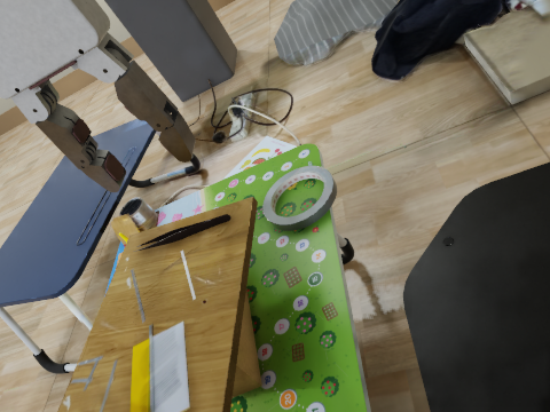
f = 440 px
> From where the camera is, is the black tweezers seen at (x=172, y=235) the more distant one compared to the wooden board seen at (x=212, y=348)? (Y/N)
Y.
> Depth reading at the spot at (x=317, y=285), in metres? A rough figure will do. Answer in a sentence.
The distance from the camera to the spot at (x=317, y=285) is 0.54 metres.
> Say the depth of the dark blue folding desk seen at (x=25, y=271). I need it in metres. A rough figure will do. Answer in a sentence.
The estimated depth of the dark blue folding desk seen at (x=25, y=271) from the camera is 0.99 metres.
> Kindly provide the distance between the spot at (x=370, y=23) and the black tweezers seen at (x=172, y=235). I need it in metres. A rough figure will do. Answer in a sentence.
The direct distance between the spot at (x=370, y=23) and the black tweezers seen at (x=172, y=235) works out to 1.27 metres.
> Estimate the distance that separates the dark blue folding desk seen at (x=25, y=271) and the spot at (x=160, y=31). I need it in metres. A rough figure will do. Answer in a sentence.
A straight line from the dark blue folding desk seen at (x=25, y=271) to the spot at (x=160, y=31) would be 1.09 metres long.
